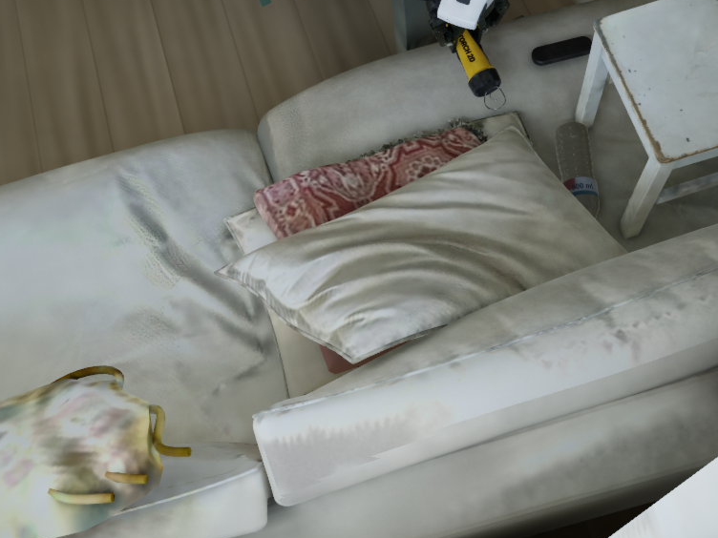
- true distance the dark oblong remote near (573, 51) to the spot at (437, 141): 1.1 ft
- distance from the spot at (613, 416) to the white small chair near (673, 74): 1.8 ft
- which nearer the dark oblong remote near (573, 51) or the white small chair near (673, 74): The white small chair
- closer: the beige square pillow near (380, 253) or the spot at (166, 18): The beige square pillow near (380, 253)
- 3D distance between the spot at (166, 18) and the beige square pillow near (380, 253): 4.6 ft
